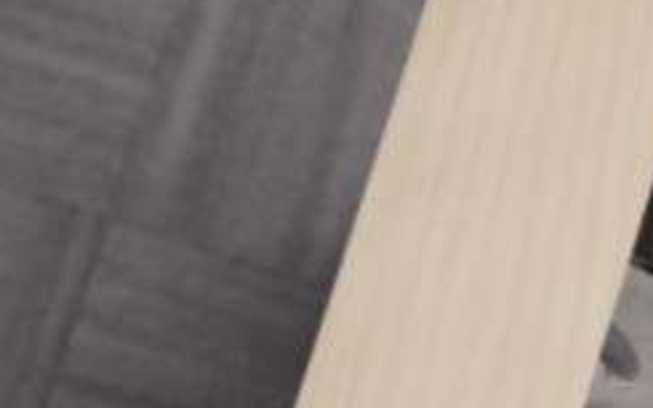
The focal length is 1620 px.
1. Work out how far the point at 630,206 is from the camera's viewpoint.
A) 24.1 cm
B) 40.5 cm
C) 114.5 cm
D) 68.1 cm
D
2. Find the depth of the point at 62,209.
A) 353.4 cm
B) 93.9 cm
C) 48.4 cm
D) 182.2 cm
D
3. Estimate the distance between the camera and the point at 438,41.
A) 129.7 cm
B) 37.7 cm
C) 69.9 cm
C
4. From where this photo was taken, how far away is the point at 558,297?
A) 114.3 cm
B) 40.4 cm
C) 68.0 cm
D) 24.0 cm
C
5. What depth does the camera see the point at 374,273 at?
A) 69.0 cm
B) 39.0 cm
A
